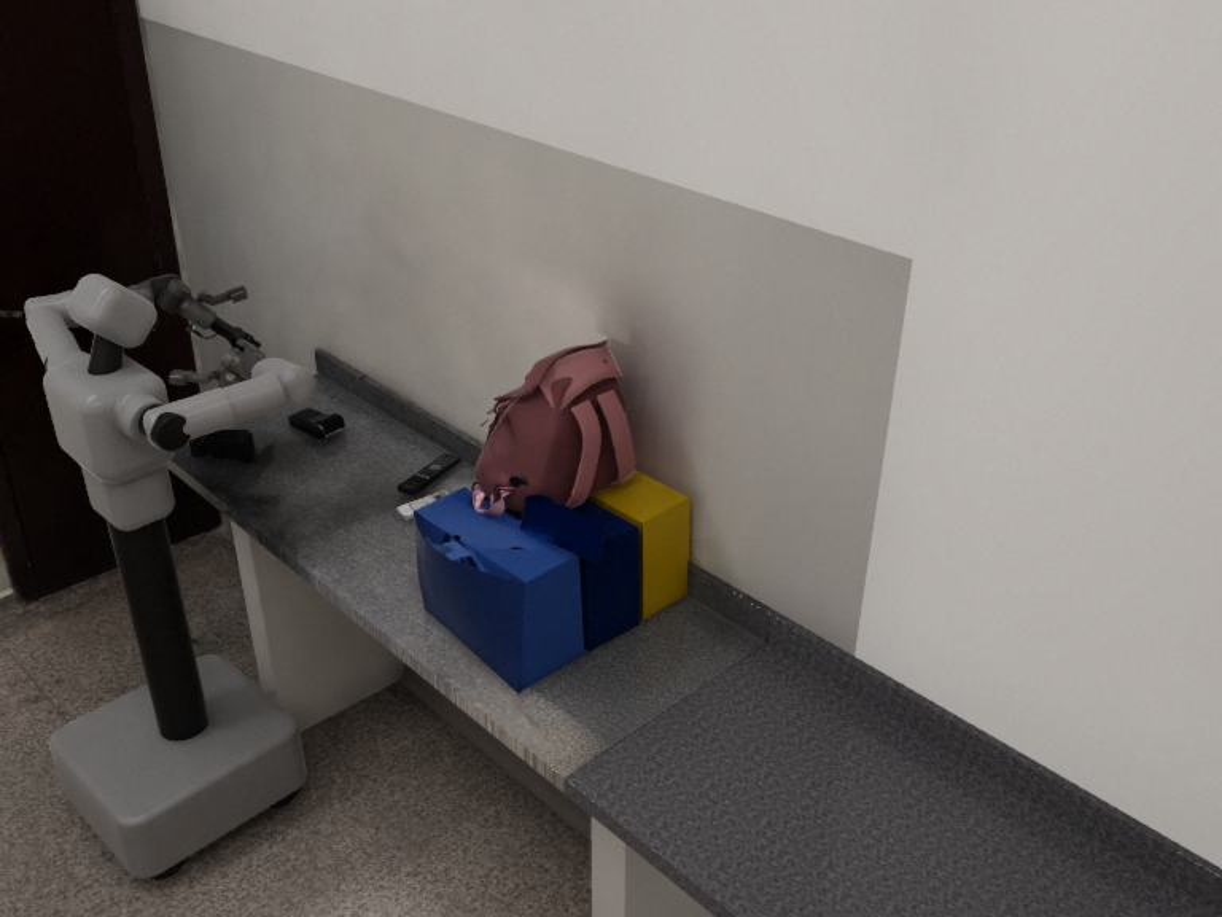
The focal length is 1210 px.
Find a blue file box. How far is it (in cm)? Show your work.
Location: (540, 628)
Edge pixels: (419, 507), (582, 655)
Size in pixels = sqrt((582 - 419)^2 + (655 - 507)^2) = 220 px
Actual size ≈ 45.0 cm
Depth = focal length * actual size / size in pixels = 1210 * 45.0 / 220 = 247.5 cm
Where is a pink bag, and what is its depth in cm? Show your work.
Location: (552, 430)
Edge pixels: (487, 438), (626, 418)
Size in pixels = sqrt((626 - 487)^2 + (438 - 418)^2) = 140 px
Actual size ≈ 29.5 cm
Depth = focal length * actual size / size in pixels = 1210 * 29.5 / 140 = 255.0 cm
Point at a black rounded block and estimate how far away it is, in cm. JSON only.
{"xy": [306, 417], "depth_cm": 329.2}
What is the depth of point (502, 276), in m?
2.81
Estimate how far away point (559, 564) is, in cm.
232.1
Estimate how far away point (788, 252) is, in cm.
215.6
